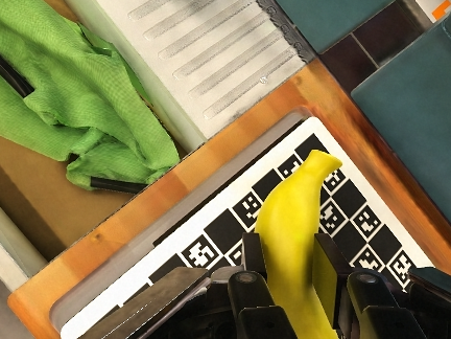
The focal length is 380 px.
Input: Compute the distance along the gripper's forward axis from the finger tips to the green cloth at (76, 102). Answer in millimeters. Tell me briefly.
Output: 184 mm.
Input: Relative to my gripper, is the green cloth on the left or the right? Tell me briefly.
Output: Left.
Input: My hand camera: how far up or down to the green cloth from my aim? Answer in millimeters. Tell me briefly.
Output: A correction of 55 mm up.
